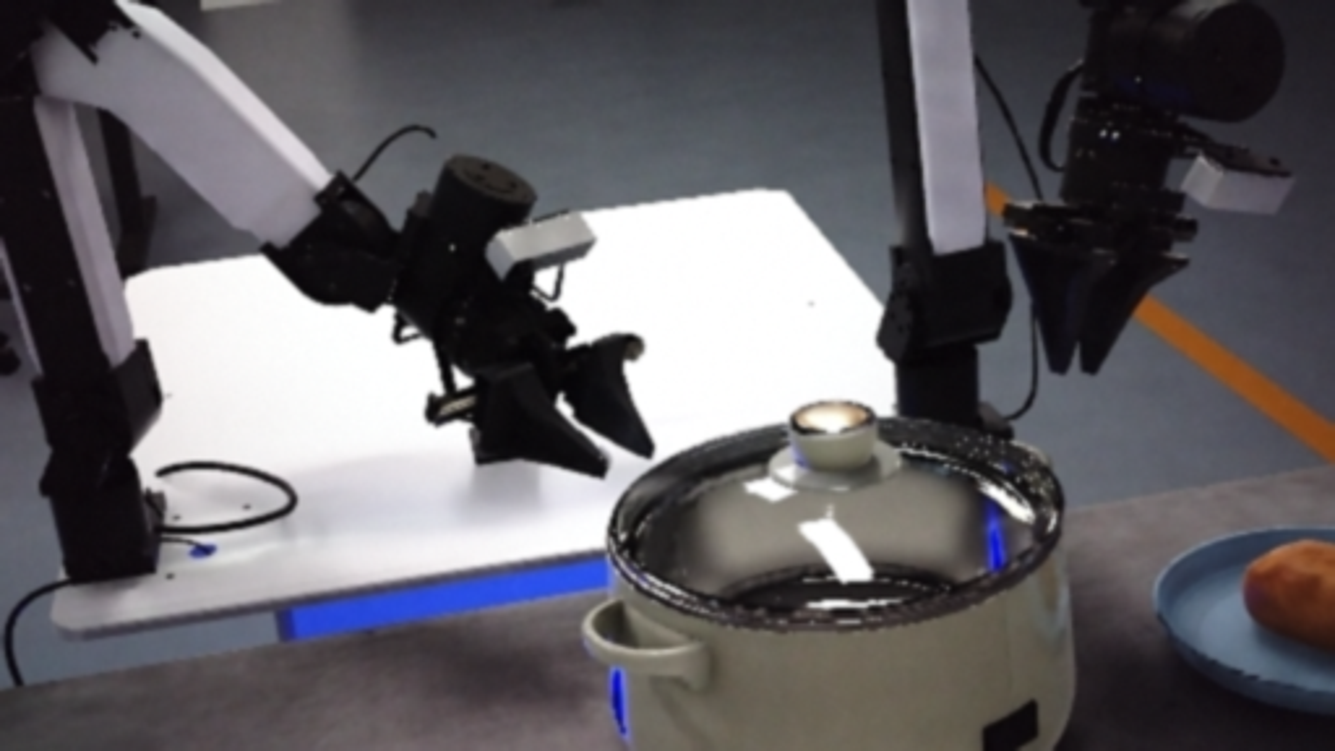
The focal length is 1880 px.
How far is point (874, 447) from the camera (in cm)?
97.2
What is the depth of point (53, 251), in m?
1.192
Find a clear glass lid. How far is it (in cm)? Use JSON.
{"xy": [911, 504], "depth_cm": 93.9}
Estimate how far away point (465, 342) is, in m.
1.157
